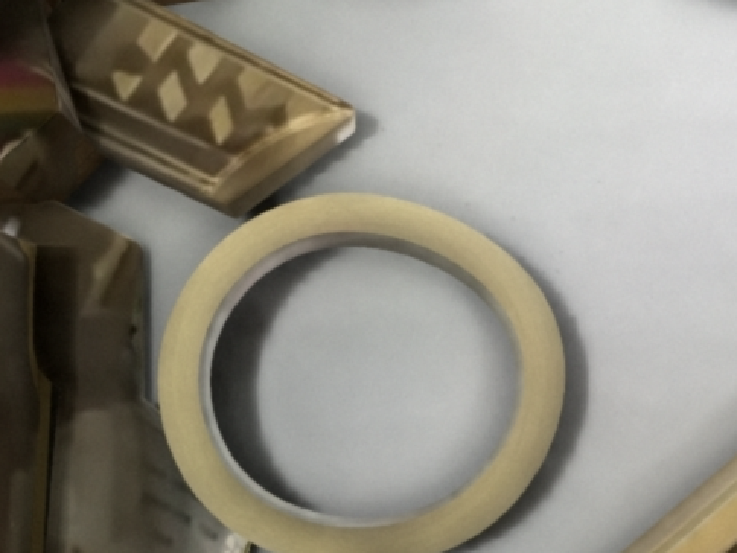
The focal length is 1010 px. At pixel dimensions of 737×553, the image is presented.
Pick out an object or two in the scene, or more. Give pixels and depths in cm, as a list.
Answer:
- beige masking tape roll [334,218]: 25.6 cm

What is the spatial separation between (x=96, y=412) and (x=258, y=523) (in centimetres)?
5.1

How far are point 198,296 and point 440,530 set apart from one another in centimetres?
8.3

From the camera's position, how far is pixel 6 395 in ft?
0.787

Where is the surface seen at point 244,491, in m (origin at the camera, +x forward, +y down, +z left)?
(0.243, 0.052, 0.030)

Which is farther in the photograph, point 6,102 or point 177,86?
point 177,86

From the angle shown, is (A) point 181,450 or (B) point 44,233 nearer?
(A) point 181,450

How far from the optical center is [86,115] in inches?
10.19

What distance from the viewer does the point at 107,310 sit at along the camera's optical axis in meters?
0.261

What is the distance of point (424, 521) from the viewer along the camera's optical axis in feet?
0.821

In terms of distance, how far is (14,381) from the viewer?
0.245 m

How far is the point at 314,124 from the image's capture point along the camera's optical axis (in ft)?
0.862

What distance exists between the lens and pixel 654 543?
25.5 cm

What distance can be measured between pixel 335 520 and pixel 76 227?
10.2 cm

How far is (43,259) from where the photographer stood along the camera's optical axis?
0.259 meters

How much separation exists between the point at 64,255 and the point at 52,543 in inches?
2.90

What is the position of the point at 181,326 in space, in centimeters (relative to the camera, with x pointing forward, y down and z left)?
(24.4, 1.2, 4.5)
